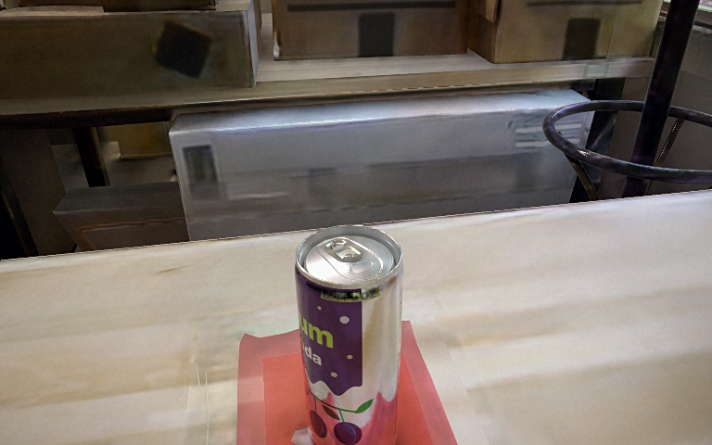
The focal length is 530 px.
Q: Which has the larger distance to the camera, point <395, 92> or the black stand seen at <661, 95>?
[A] the black stand seen at <661, 95>
[B] point <395, 92>
A: [B] point <395, 92>
Q: How far is the soda can seen at <342, 329> from where the picture was taken?
[A] 4.4 in
[B] 9.5 in
A: [B] 9.5 in
Q: From this vantage point, how far off is point <183, 101>?
[A] 39.7 in
[B] 164.9 in
[C] 336.0 in
[D] 80.9 in
A: [A] 39.7 in
Q: Which one's nearer, point <32, 389> or point <573, 132>?
[A] point <573, 132>
[B] point <32, 389>
A: [B] point <32, 389>
Q: How far is point <524, 116> from where the picture was taken?
[A] 42.2 in
[B] 29.5 in
[C] 60.2 in
A: [A] 42.2 in
Q: is point <125, 424> closer than 30 in to the camera
[A] Yes
[B] No
A: [A] Yes
Q: Estimate how far from the lens point <180, 131> is.
[A] 85.3 in
[B] 187.4 in
[C] 412.1 in
[D] 38.8 in
A: [D] 38.8 in
Q: Based on this photo, what's the distance between the soda can seen at <342, 329> and the black stand seen at <661, 95>?
[A] 43.4 in
[B] 29.9 in
A: [B] 29.9 in
